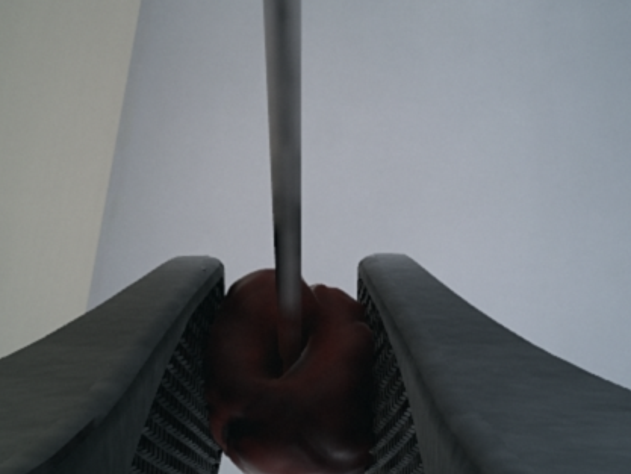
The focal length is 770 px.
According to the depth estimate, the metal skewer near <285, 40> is 5.1 centimetres from the camera.
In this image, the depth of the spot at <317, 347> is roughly 8.5 centimetres.
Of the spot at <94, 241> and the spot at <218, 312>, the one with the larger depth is the spot at <94, 241>.
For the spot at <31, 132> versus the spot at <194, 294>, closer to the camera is the spot at <194, 294>.
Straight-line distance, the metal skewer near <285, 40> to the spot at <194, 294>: 3.5 centimetres.
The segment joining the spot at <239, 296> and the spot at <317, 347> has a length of 1.0 centimetres.
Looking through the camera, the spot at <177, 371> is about 7.2 centimetres away.
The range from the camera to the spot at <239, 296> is 8.6 centimetres.
